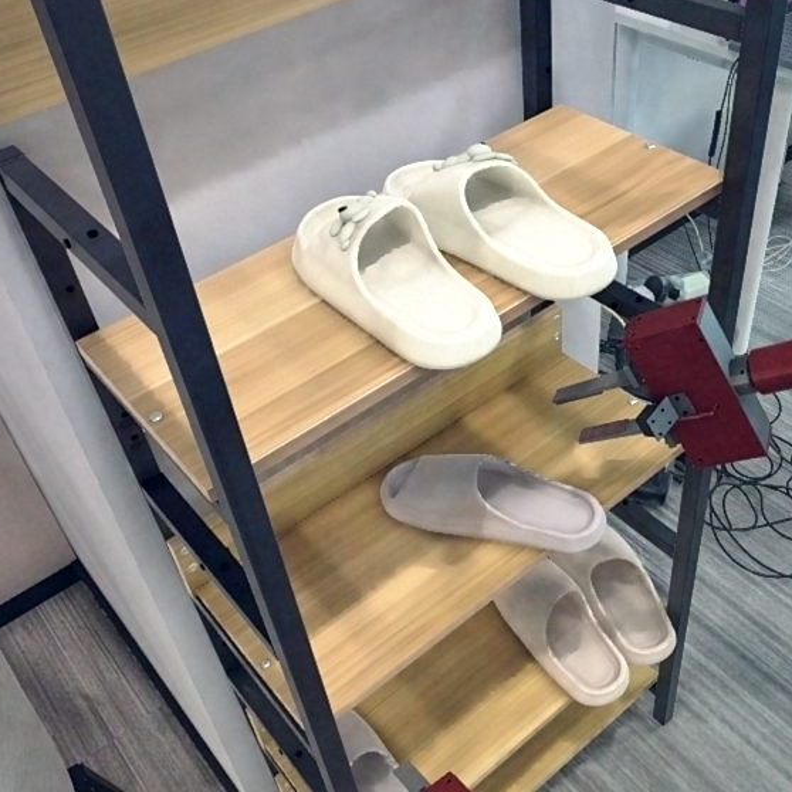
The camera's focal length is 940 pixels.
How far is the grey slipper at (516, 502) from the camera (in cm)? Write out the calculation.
True size ~ 26.7 cm
Endpoints: (383, 480), (606, 517)
Size in the image = sqrt((606 - 383)**2 + (517 - 480)**2) = 226 px
Distance from the camera = focal length * true size / size in the image = 940 * 26.7 / 226 = 111.1 cm
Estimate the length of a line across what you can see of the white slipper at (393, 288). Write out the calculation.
True size ~ 10.1 cm
Endpoints: (363, 329), (432, 239)
Size in the image = sqrt((432 - 363)**2 + (329 - 239)**2) = 113 px
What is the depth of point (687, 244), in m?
2.654
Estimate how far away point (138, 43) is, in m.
0.710
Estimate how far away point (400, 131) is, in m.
1.001
